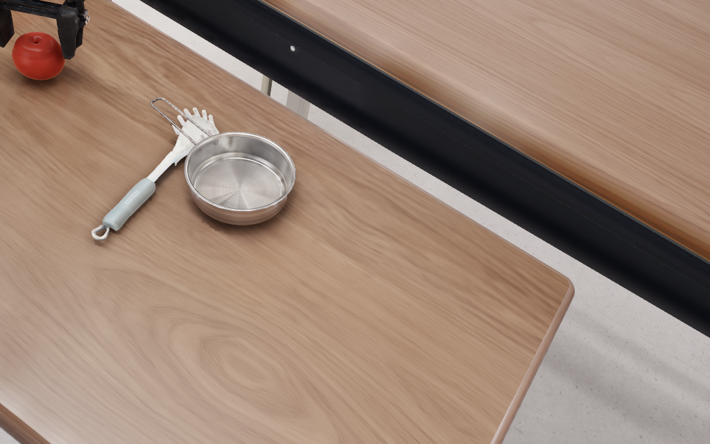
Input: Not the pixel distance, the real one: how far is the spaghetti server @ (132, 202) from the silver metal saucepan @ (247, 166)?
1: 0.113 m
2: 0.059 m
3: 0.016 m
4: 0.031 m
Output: 1
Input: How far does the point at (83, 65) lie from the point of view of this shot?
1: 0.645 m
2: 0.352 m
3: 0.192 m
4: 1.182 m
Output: 1
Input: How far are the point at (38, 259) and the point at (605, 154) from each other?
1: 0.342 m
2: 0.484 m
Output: 2
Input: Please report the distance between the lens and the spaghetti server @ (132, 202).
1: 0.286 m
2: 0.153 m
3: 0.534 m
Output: 3
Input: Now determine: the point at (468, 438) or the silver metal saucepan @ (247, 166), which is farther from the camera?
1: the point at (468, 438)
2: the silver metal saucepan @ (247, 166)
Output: 2
